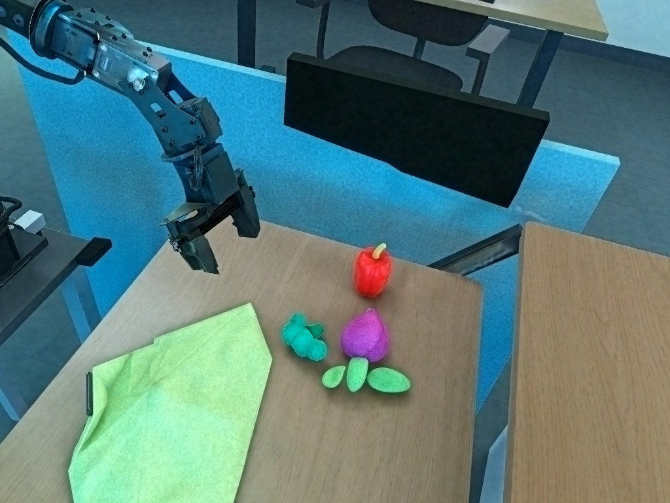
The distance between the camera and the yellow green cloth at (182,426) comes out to 46.6 centimeters.
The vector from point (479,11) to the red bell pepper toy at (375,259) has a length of 136.8 centimeters.
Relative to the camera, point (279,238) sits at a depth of 71.5 centimeters.
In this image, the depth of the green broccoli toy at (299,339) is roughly 54.9 centimeters.
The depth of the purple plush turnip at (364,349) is 55.0 centimeters.
